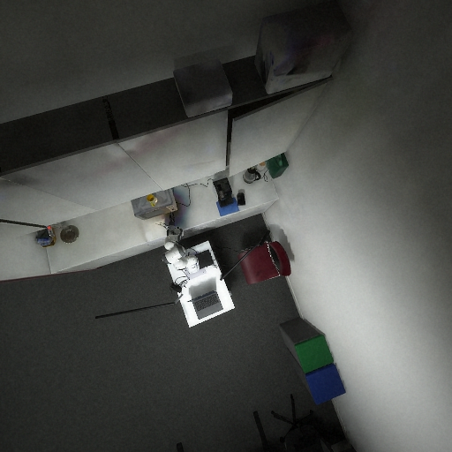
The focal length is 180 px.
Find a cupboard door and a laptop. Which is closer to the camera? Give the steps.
Cupboard door: at (79, 173), depth ≈ 105.5 cm
Laptop: at (206, 303), depth ≈ 222.4 cm
Compare the depths: 105.5 < 222.4
Closer: cupboard door
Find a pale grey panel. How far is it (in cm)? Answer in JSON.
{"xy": [13, 230], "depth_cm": 141.9}
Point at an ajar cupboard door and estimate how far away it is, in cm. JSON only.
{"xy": [271, 136], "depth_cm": 129.8}
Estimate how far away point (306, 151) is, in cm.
146.0
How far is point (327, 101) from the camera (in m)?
1.106
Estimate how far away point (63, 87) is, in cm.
86.9
